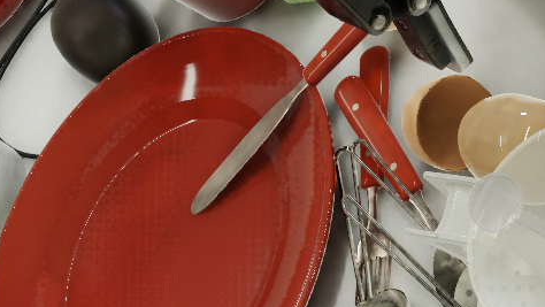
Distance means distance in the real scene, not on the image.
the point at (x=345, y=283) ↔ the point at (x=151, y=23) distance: 9.9 in
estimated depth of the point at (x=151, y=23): 31.3 in
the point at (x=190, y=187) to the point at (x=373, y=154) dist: 5.3 in
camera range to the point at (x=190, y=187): 28.2 in
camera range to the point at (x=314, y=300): 24.8 in
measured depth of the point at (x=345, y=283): 24.4 in
